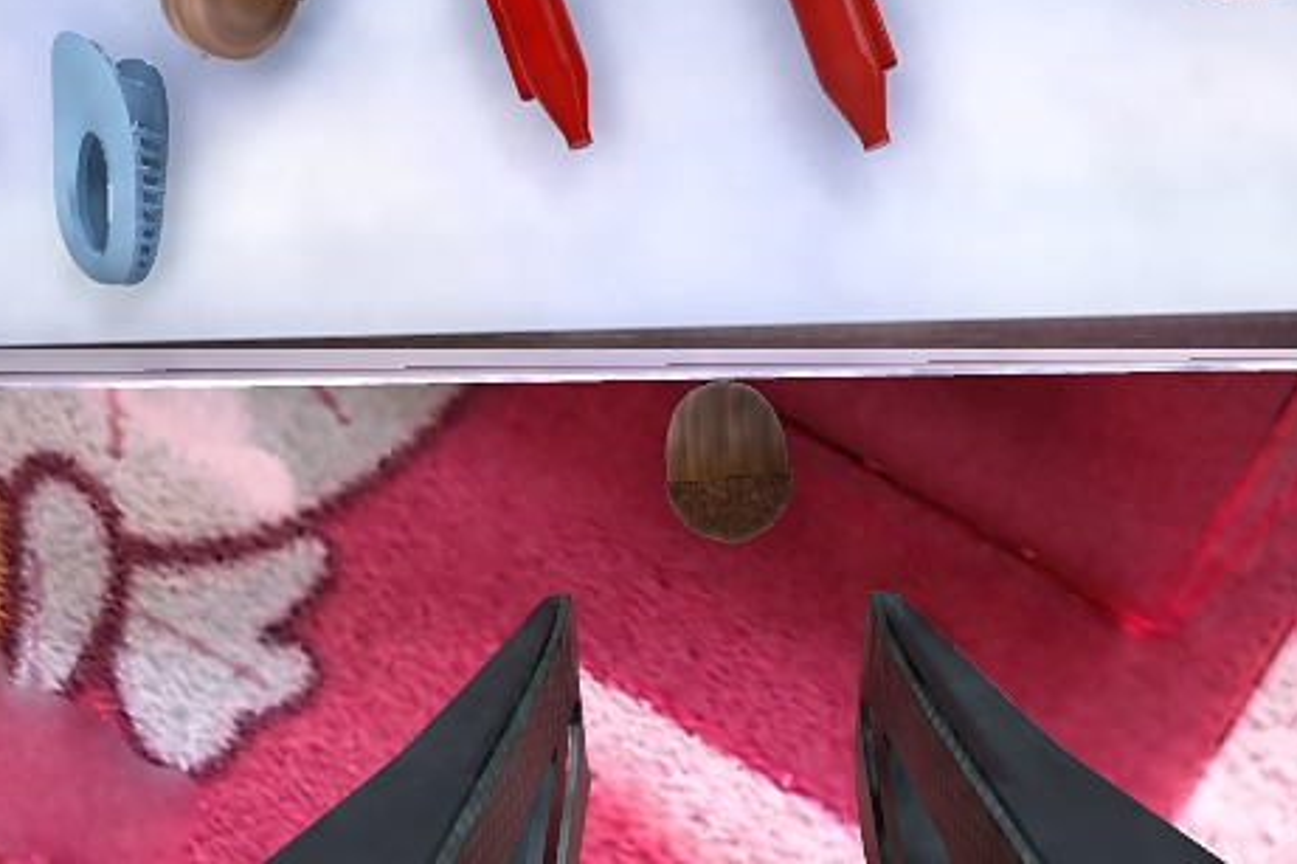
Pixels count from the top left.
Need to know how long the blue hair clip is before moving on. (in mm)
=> 34 millimeters
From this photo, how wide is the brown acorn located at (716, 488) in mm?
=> 17 millimeters
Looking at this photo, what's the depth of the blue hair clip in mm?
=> 129 millimeters
